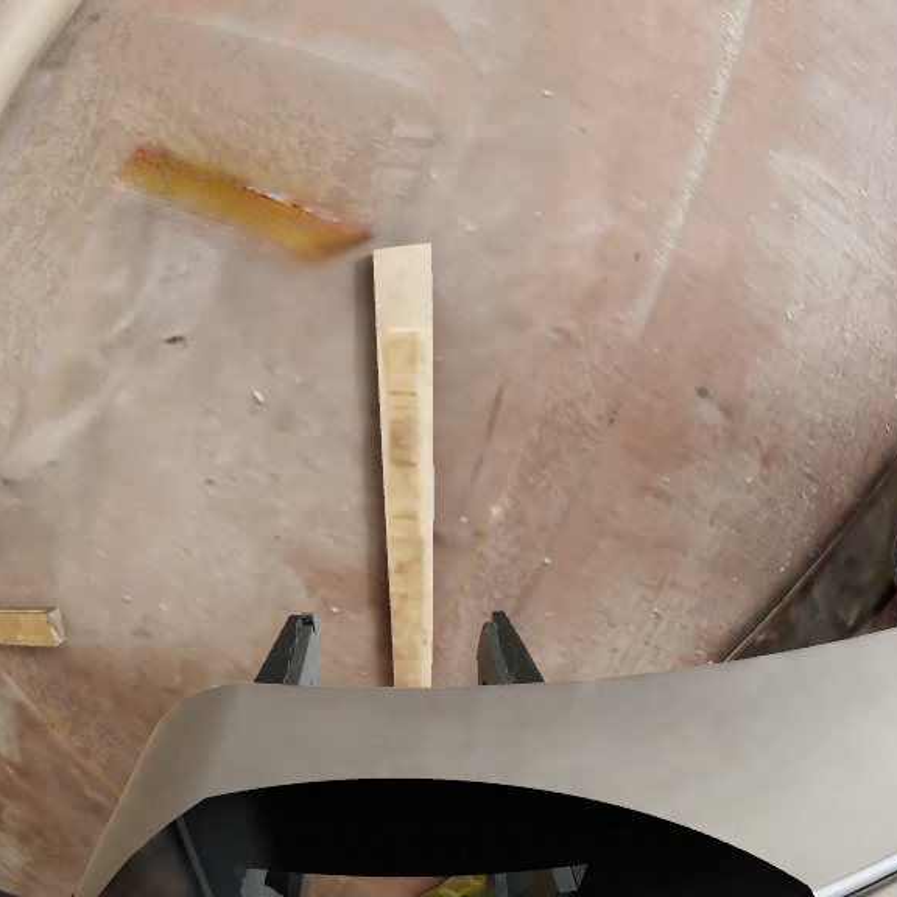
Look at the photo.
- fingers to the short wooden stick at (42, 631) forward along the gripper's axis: 21 millimeters
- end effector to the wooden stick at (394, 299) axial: 82 millimeters
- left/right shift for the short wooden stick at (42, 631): left: 120 millimeters
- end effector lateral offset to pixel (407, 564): right: 3 millimeters
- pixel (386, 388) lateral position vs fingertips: left: 3 millimeters
